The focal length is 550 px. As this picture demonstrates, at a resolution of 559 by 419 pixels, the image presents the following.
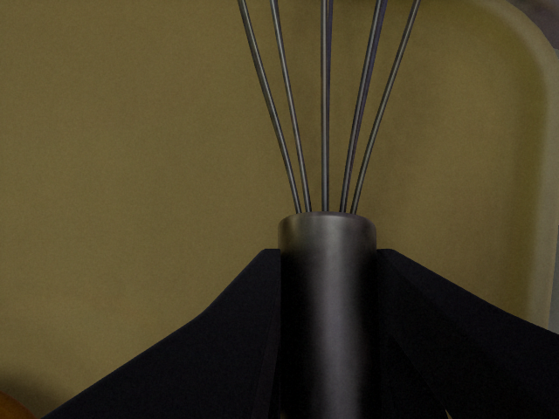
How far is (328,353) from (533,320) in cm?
7.2

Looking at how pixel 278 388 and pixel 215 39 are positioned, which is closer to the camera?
pixel 278 388

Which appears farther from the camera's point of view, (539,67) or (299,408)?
(539,67)

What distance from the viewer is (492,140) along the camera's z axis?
151 millimetres

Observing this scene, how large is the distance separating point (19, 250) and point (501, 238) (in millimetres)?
126

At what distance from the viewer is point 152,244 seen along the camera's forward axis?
5.66 inches

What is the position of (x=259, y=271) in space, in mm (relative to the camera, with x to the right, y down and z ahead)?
(-3, 8, 72)

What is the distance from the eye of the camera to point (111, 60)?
15.7 centimetres

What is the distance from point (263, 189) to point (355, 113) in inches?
2.57

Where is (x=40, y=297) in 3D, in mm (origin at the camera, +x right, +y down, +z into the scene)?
(-61, 23, 140)

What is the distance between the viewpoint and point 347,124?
0.15 meters

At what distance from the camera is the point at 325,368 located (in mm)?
80

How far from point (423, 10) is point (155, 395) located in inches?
5.70

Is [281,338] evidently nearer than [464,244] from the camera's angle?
Yes

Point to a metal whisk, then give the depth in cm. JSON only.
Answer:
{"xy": [334, 248], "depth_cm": 8.3}

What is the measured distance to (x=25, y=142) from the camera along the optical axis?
5.92 inches

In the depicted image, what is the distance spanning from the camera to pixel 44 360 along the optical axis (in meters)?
0.14

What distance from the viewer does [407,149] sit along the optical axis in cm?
15.0
